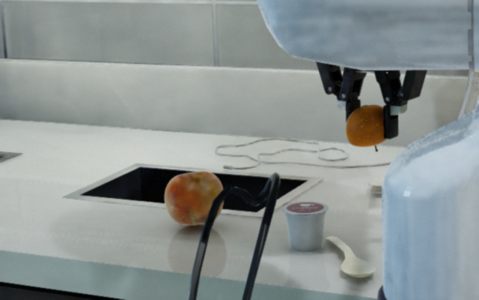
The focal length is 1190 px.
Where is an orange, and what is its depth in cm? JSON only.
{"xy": [358, 133], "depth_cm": 130.5}
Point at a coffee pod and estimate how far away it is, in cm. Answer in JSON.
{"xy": [299, 230], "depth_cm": 128.0}
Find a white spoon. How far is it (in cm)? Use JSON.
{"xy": [350, 260], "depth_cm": 123.4}
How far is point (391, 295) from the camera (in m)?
0.72
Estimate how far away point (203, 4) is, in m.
1.84
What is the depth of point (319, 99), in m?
1.77
